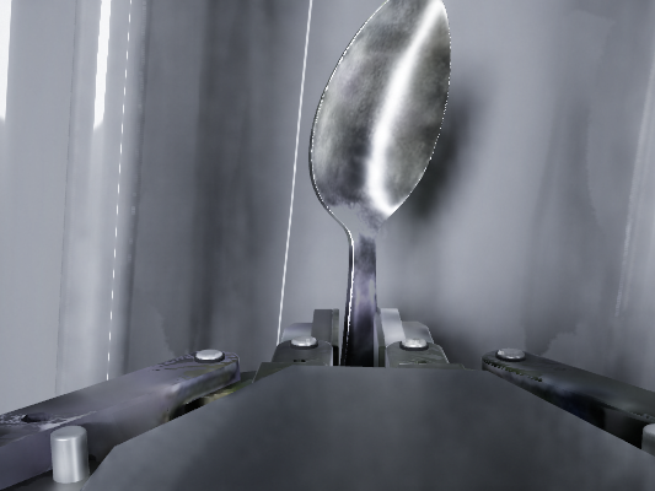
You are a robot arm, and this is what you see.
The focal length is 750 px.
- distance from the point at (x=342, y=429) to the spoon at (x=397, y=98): 148 mm.
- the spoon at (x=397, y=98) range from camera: 190 mm.
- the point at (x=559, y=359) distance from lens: 194 mm.
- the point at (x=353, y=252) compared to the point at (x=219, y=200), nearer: The point at (x=353, y=252).
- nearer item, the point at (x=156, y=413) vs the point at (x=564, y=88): The point at (x=156, y=413).
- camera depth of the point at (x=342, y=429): 52 mm.
